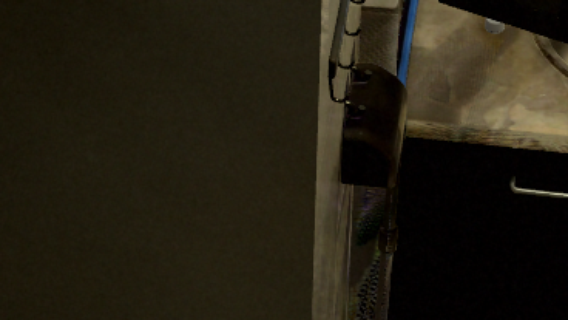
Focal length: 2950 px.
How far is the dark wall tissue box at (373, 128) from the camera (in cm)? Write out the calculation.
Physical size ≈ 18.5 cm
Endpoints: (371, 186), (377, 65)
Size in pixels = √((377 - 371)² + (186 - 65)²) = 121 px
Distance from the camera = focal length × physical size / size in pixels = 2950 × 18.5 / 121 = 451.0 cm
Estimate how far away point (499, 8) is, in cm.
416.8
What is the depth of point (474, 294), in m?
4.76
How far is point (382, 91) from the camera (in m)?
4.32
